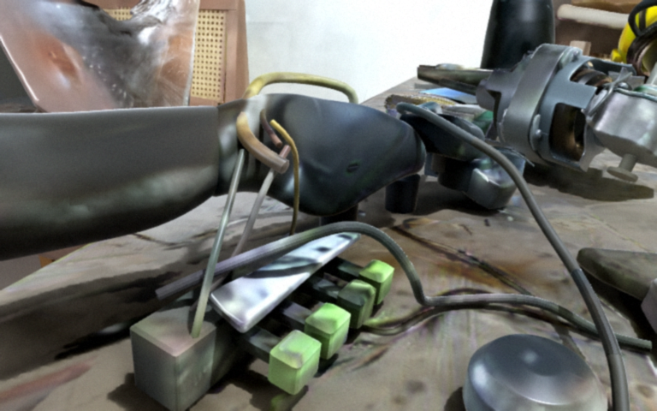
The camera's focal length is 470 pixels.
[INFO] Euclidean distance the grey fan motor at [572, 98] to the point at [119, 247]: 270 millimetres
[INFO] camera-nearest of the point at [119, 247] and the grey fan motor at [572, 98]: the point at [119, 247]
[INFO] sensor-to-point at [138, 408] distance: 130 millimetres
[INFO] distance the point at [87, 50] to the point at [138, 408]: 820 millimetres
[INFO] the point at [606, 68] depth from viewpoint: 316 millimetres
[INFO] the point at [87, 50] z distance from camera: 794 millimetres
